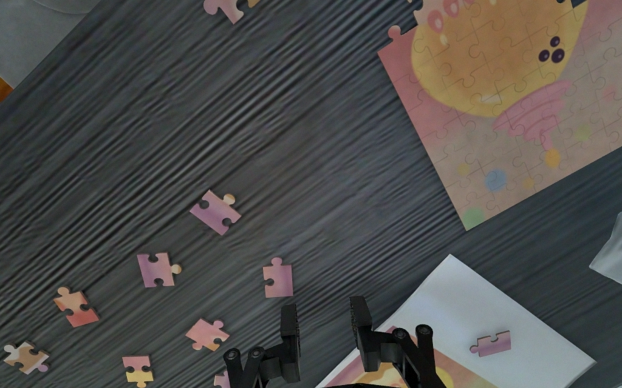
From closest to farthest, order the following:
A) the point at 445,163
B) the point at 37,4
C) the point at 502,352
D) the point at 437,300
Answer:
the point at 445,163, the point at 437,300, the point at 502,352, the point at 37,4

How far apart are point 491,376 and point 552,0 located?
8.93 inches

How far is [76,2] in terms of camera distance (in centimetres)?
48.7

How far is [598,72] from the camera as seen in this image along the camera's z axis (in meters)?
0.156

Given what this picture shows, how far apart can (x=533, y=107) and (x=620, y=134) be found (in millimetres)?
52

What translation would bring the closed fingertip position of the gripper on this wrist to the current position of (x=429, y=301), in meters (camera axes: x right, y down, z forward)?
(0.064, 0.000, 0.025)

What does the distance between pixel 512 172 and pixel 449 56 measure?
2.76 inches

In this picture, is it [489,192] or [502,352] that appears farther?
[502,352]

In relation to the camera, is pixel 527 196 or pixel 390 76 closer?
pixel 390 76

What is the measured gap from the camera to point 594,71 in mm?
155

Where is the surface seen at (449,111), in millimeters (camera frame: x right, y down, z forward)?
(66, -40, 158)

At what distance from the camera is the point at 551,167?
17.2cm

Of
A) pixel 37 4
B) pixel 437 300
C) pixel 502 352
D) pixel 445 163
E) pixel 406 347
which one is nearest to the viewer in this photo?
pixel 406 347

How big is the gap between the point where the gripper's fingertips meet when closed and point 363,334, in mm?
26

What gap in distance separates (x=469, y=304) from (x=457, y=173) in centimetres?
8.8

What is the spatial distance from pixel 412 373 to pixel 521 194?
109 millimetres

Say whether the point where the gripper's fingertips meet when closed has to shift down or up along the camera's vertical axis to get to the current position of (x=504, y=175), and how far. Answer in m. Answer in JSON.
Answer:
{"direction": "up", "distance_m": 0.074}

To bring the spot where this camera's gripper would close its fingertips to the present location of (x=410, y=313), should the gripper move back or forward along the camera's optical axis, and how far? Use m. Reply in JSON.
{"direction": "forward", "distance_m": 0.027}

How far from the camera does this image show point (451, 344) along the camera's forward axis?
21.4cm

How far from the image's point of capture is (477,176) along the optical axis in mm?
171

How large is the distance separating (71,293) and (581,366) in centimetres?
32.8

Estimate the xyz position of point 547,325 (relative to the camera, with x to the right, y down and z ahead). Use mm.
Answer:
(152, 85, 213)

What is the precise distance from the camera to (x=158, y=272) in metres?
0.179

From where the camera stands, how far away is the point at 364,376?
218mm

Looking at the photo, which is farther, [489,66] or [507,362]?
[507,362]

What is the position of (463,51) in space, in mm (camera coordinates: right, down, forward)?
(68, -64, 148)

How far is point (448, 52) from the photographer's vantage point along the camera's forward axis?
0.485 ft
